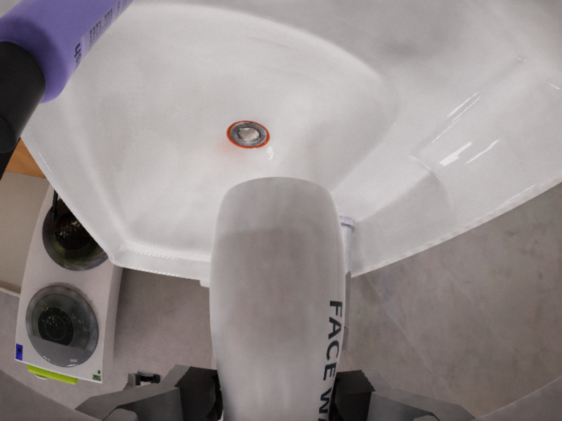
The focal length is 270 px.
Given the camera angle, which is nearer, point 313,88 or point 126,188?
point 313,88

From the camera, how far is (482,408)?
179 mm

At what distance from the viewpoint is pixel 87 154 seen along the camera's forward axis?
25.6 cm

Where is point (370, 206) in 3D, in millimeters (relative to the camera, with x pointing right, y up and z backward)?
(122, 5, -359)

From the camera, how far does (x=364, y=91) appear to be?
0.804ft

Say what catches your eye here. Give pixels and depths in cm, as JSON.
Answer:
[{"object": "white bottle", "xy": [276, 222], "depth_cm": 6.9}]

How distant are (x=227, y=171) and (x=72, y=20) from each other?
45.0 centimetres

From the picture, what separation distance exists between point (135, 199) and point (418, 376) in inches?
20.65

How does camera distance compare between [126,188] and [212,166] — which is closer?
[126,188]

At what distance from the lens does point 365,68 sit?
0.613 ft

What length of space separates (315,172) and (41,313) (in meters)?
1.697

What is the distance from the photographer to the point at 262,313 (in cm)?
6.0

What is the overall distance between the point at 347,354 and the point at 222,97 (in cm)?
46.7

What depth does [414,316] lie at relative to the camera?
0.320 m

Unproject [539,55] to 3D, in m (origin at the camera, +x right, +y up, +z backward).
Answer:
(0.184, 0.111, -0.108)

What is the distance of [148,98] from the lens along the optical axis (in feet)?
0.905

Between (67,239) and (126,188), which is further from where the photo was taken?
(67,239)

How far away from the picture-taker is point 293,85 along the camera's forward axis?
0.310m
